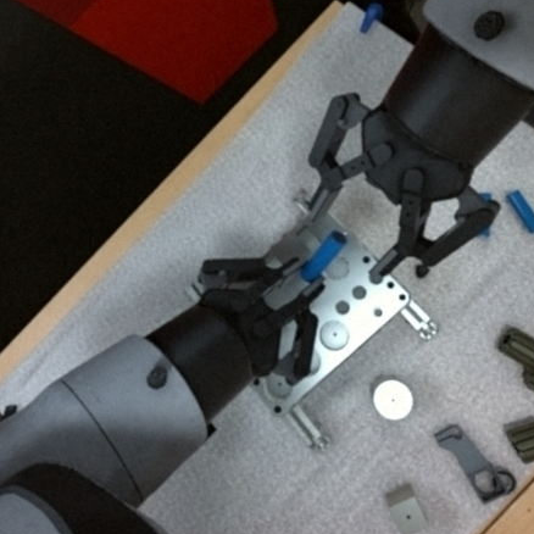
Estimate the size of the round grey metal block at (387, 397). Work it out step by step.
True span ~ 5.0 cm
Edge pixels: (373, 397), (411, 397)
Span in the image = 411 - 373 = 38 px
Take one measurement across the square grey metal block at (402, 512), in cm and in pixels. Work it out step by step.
True span ~ 3.9 cm
Edge pixels: (392, 517), (420, 504)
Span in the image = sqrt((420 - 392)**2 + (517 - 504)**2) = 31 px
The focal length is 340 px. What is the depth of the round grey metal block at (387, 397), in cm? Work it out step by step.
Depth = focal length * true span / span in the image = 340 * 5.0 / 38 = 44.7 cm
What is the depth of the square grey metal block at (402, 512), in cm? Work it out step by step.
Depth = focal length * true span / span in the image = 340 * 3.9 / 31 = 42.8 cm
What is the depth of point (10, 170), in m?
0.73
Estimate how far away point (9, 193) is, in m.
0.77
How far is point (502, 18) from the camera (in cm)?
14.7
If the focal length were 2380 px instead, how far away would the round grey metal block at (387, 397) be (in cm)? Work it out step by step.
Depth = focal length * true span / span in the image = 2380 * 5.0 / 38 = 313.2 cm
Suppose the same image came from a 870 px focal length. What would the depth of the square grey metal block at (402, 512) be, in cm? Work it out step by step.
Depth = focal length * true span / span in the image = 870 * 3.9 / 31 = 109.5 cm
